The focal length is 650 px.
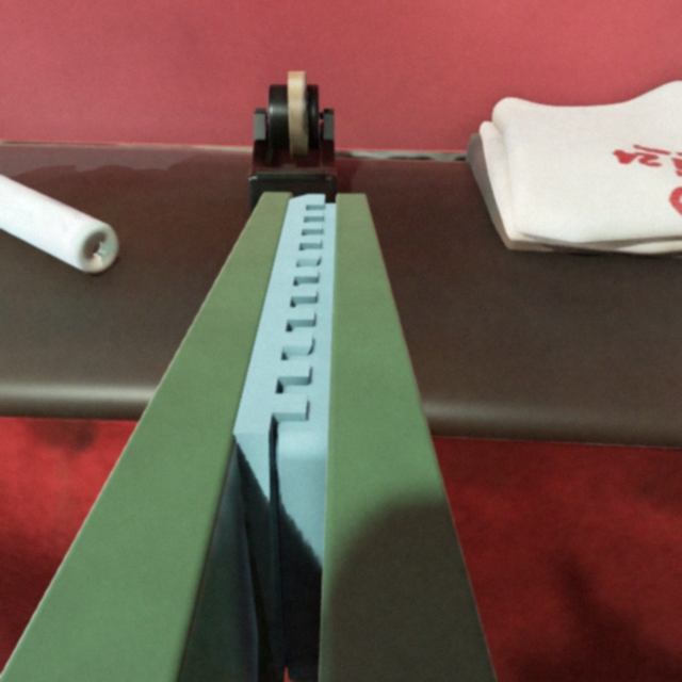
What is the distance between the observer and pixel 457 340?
0.565 metres

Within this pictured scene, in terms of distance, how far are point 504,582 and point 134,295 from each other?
0.450m

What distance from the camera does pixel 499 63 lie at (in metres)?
0.844

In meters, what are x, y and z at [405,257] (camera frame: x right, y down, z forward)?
(0.063, -0.082, 0.638)

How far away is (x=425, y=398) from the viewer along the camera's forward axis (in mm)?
533

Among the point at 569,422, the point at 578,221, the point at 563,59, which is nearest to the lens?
the point at 569,422

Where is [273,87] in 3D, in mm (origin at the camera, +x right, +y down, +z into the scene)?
(-74, -275, 710)

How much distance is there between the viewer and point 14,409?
1.787 ft

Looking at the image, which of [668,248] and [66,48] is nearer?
[668,248]

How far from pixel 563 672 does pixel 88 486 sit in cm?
54.5

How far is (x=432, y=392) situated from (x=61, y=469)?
0.339 meters

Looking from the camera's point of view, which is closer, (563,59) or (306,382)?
(306,382)

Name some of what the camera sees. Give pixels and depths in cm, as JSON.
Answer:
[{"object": "stamped towel", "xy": [620, 185], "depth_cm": 62.5}, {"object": "beige tape roll", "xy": [301, 94], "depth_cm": 68.9}, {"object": "flat irregular sheet", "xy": [95, 158], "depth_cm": 82.3}]

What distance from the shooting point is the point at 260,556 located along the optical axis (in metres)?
0.039

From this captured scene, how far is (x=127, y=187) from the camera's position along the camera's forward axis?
2.472 feet

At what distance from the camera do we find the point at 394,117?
0.895 metres

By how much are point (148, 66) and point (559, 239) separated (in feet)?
1.947

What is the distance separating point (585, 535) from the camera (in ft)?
1.973
